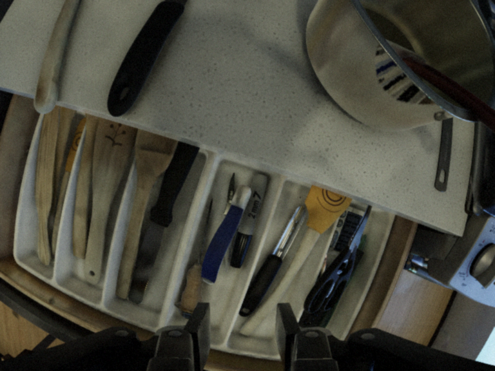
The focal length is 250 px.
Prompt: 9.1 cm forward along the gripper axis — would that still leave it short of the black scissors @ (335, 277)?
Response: Yes.

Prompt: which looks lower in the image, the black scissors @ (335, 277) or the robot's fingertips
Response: The robot's fingertips.

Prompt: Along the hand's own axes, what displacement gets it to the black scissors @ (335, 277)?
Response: Right 12.6 cm, down 3.6 cm, forward 21.1 cm.

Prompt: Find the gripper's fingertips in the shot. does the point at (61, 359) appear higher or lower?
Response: Lower.

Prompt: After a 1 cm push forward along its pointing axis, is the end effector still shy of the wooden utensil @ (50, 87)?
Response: Yes.

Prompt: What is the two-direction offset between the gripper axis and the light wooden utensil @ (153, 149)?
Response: Left 11.5 cm, up 13.4 cm.

